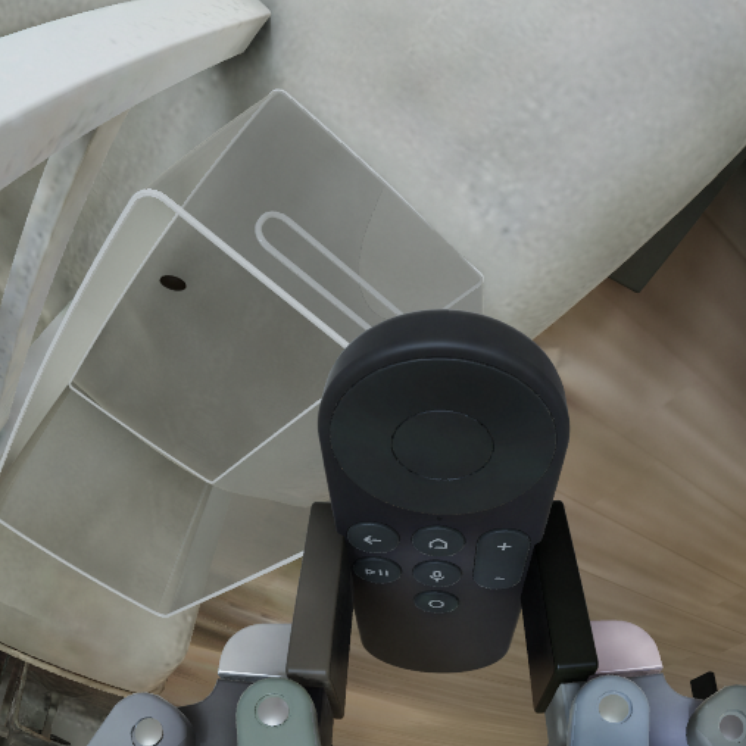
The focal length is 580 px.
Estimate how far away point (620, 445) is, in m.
1.051
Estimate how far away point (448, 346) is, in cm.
7.2
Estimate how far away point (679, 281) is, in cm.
79.8
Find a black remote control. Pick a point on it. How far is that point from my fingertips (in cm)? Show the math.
Where the fingertips would meet: at (438, 528), depth ≈ 11.7 cm
Black remote control: at (448, 445), depth ≈ 8.4 cm
Ahead = object depth - fingertip depth = 8.4 - 11.7 = -3.3 cm
Right of the fingertips ≈ 0.1 cm
Down from the fingertips ≈ -2.0 cm
Straight-line distance = sqrt(ahead^2 + right^2 + down^2) = sqrt((-3.3)^2 + 0.1^2 + (-2.0)^2) = 3.9 cm
